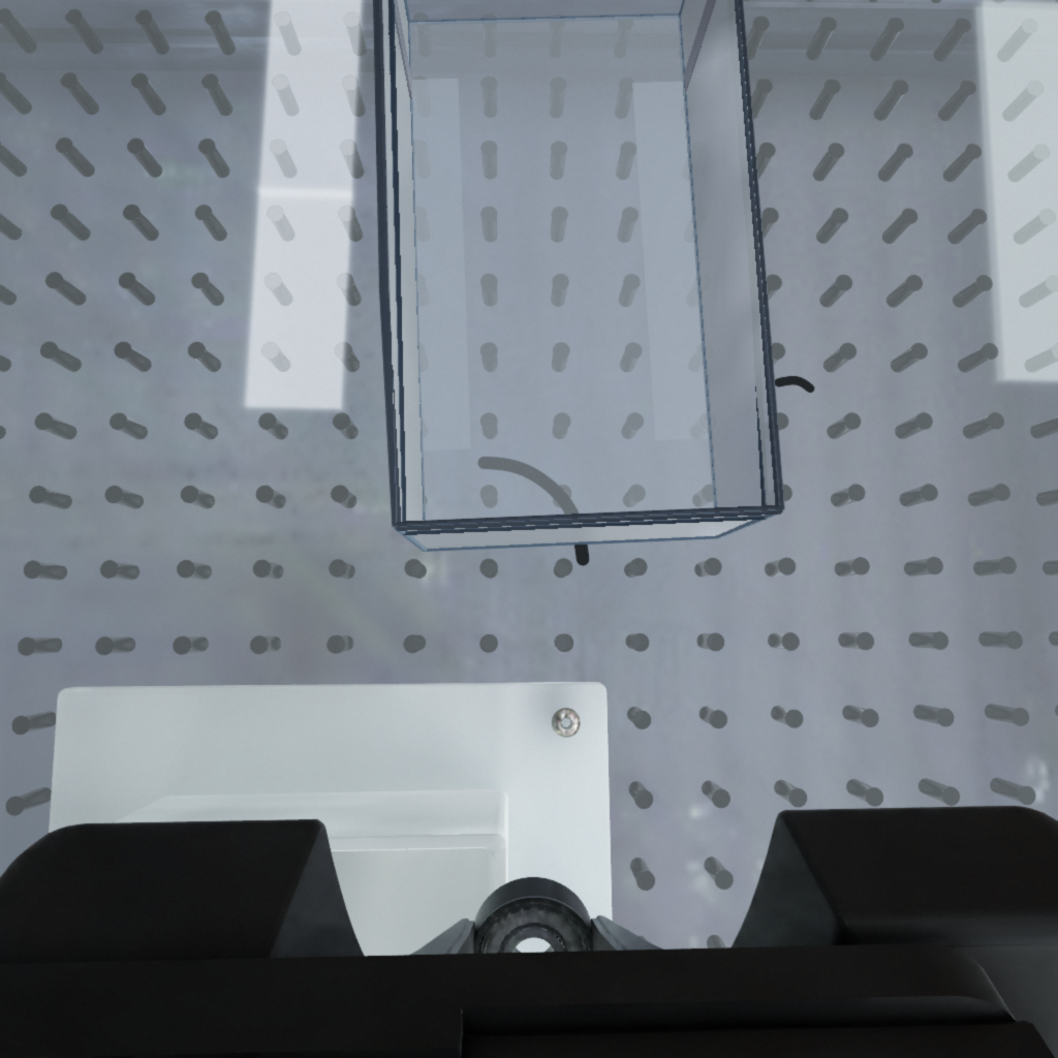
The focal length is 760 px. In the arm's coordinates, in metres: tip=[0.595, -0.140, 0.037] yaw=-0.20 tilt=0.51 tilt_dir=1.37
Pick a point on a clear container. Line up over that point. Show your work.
Clear container: at (593, 320)
Spot straight below the gripper: (522, 819)
Offset right in the image ≈ 0.027 m
Offset up in the image ≈ 0.164 m
Image right, in the arm's axes = (cos(yaw), sin(yaw)) = (cos(-0.20), sin(-0.20)) = (0.980, -0.199)
Image up, in the arm's axes = (-sin(yaw), cos(yaw)) = (0.199, 0.980)
Move = offset right × image right + offset up × image up = 0.027 × (0.980, -0.199) + 0.164 × (0.199, 0.980) = (0.059, 0.155) m
New position = tip + move = (0.595, -0.140) + (0.059, 0.155) = (0.654, 0.015) m
Distance to move = √(0.059² + 0.155²) = 0.166 m
Lined up already (within 0.02 m)? 0.166 ≥ 0.02, so no
